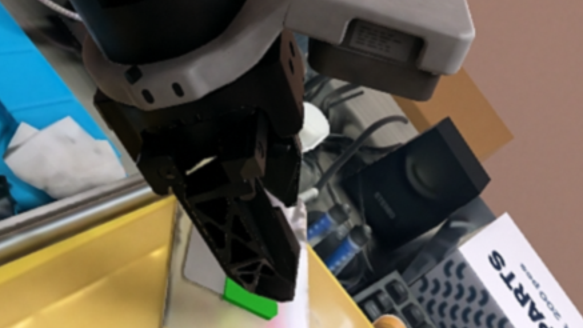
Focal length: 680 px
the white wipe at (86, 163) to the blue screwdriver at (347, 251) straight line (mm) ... 172
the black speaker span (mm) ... 121
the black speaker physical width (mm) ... 81
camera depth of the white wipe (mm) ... 426
